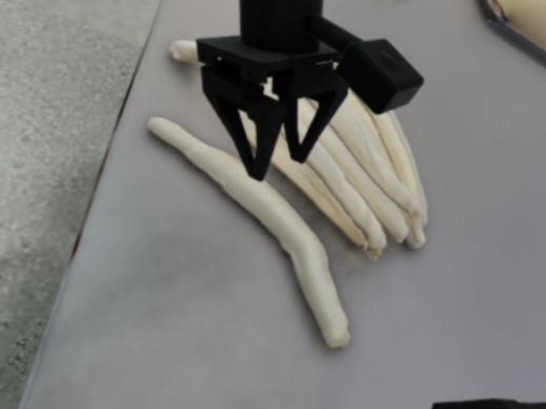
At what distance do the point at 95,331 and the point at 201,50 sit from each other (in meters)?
0.226

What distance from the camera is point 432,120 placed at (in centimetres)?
71.0

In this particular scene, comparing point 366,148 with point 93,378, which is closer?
point 93,378

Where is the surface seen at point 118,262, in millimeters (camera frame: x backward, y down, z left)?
(-378, 52, 126)

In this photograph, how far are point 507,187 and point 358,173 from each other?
38.9 cm

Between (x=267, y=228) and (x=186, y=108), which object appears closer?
(x=267, y=228)

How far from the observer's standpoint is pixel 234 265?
0.413m

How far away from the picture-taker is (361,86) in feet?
0.811

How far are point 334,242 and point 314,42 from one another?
0.807 ft

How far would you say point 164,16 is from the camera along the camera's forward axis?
0.573 meters

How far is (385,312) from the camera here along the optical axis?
446mm

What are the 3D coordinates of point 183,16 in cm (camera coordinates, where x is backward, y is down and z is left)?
(-58.8, -24.4, 10.6)

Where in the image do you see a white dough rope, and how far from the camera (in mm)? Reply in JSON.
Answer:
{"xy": [277, 214], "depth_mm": 440}

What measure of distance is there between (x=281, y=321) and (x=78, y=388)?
0.553 feet

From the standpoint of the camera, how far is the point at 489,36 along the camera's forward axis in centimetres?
107.1

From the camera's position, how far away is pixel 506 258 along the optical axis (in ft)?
1.916

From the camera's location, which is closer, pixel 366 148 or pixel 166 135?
pixel 166 135

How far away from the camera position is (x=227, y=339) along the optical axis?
0.371 m
